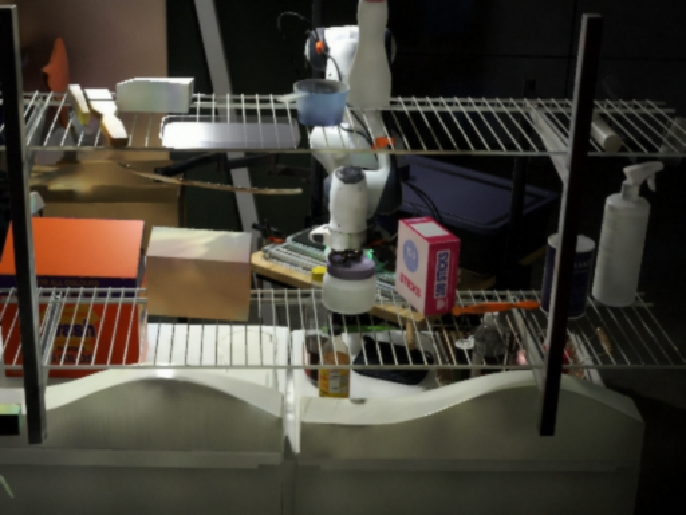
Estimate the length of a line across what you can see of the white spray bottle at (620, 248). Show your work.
Actual size ~ 27.4 cm
Opposite edges: (608, 305), (638, 163)
Apparent size = sqrt((638 - 608)**2 + (305 - 163)**2) = 145 px
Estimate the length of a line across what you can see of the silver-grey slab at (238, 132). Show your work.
Actual size ~ 21.9 cm
Opposite edges: (160, 132), (299, 132)
Apparent size = 299 - 160 = 139 px
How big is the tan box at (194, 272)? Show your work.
Actual size ~ 18.1 cm
Opposite edges: (146, 270), (250, 276)
Apparent size = sqrt((250 - 146)**2 + (276 - 270)**2) = 104 px
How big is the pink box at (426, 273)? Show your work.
Actual size ~ 18.7 cm
Opposite edges: (424, 316), (430, 217)
Apparent size = sqrt((430 - 424)**2 + (316 - 217)**2) = 99 px
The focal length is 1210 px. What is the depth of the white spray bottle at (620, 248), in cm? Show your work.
Depth = focal length * actual size / apparent size = 1210 * 27.4 / 145 = 228.6 cm
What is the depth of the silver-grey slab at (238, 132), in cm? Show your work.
Depth = focal length * actual size / apparent size = 1210 * 21.9 / 139 = 190.6 cm
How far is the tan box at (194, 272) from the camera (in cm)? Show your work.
Depth = focal length * actual size / apparent size = 1210 * 18.1 / 104 = 210.6 cm
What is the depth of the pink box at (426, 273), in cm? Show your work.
Depth = focal length * actual size / apparent size = 1210 * 18.7 / 99 = 228.6 cm
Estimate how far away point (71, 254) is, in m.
2.508
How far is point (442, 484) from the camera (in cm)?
237.8
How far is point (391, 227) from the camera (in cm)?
349.9
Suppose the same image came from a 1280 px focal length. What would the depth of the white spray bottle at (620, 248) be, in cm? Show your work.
Depth = focal length * actual size / apparent size = 1280 * 27.4 / 145 = 241.9 cm
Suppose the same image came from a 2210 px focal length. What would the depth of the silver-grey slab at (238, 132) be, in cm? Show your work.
Depth = focal length * actual size / apparent size = 2210 * 21.9 / 139 = 348.2 cm
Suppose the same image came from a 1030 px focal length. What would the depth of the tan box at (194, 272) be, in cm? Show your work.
Depth = focal length * actual size / apparent size = 1030 * 18.1 / 104 = 179.3 cm
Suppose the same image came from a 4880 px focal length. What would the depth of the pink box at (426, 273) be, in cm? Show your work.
Depth = focal length * actual size / apparent size = 4880 * 18.7 / 99 = 921.8 cm
